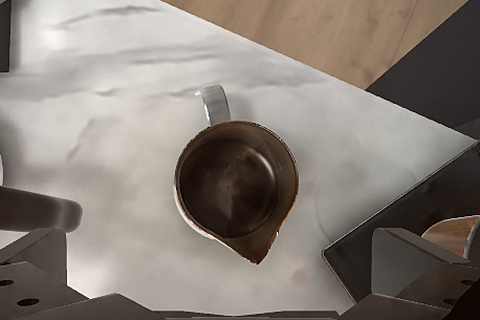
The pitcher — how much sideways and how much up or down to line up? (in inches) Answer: You'd go 0.5 inches to the right and 0.1 inches up.
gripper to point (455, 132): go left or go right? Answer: Looks like right.
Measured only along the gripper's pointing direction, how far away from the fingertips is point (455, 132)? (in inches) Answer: I'd say 8.1 inches.
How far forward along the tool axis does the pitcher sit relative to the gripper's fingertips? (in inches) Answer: That'd be 7.7 inches.
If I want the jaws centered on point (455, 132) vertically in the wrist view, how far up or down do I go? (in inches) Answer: 1.4 inches up in the wrist view.
